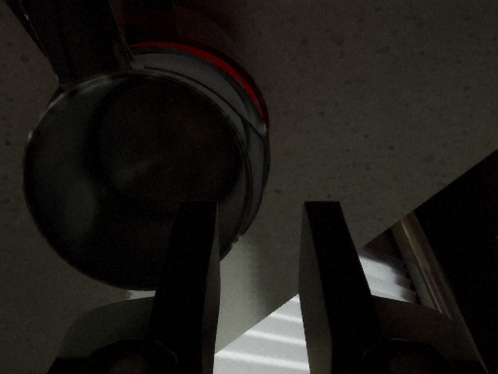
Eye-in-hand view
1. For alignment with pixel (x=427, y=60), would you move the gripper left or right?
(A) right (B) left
(A)
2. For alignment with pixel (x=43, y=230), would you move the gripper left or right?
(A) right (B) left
(B)
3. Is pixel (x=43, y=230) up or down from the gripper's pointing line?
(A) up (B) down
(B)
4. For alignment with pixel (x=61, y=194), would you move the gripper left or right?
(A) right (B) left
(B)
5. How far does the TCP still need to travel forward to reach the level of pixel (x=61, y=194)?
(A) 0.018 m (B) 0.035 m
(B)
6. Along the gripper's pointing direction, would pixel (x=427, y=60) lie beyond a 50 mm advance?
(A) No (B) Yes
(B)
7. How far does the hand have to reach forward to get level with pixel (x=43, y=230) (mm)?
22 mm.
